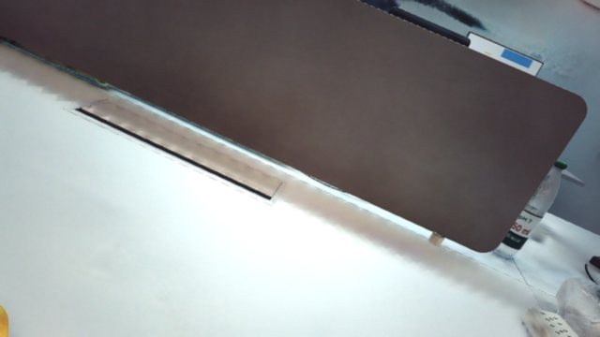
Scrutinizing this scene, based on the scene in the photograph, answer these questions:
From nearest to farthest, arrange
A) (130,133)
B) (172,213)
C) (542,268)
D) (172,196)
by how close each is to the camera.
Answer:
(172,213) < (172,196) < (130,133) < (542,268)

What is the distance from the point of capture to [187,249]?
49.8 cm

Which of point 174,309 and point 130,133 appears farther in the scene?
point 130,133

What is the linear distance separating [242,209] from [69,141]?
0.889ft

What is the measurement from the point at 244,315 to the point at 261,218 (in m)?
0.209

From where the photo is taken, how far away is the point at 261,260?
535 mm

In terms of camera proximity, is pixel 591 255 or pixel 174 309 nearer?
pixel 174 309

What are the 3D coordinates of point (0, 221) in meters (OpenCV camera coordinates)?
(-0.302, 0.053, 0.422)

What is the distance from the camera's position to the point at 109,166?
59.7 centimetres

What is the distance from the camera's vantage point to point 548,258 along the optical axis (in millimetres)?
992

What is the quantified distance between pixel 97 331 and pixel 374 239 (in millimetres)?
473

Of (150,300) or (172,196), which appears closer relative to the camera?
(150,300)

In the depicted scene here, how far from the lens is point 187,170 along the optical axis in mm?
678

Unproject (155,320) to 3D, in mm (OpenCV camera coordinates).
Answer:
(-134, 141, 387)

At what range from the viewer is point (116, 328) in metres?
0.364

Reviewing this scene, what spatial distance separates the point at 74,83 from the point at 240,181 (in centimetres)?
40.1

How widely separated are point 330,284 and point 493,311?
0.961ft

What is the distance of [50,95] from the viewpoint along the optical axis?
731mm

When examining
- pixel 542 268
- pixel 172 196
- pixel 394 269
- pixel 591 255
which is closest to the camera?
pixel 172 196

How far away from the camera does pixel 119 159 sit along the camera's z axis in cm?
62.5

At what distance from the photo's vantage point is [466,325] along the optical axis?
1.929 feet

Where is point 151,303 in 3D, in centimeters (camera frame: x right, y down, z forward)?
(-14.3, 13.0, 40.3)

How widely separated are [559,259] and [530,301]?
357mm
